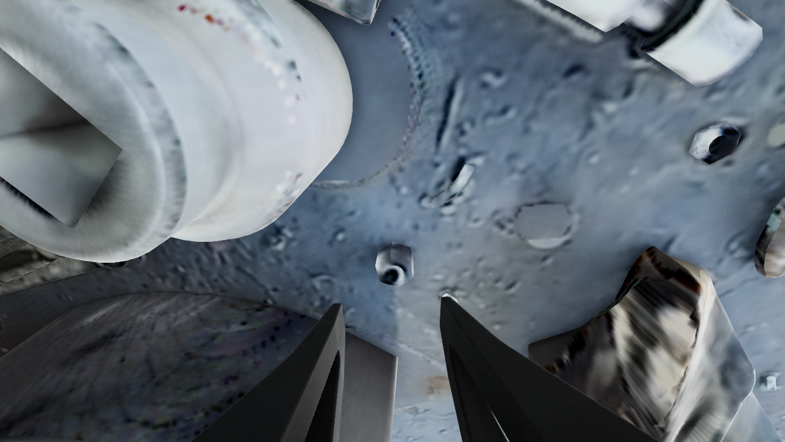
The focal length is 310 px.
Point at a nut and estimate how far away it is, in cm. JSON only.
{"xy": [395, 268], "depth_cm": 14.0}
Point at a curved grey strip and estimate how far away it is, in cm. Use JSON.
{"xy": [460, 179], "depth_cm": 12.0}
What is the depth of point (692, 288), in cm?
10.8
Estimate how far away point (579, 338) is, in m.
0.147
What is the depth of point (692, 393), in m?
0.121
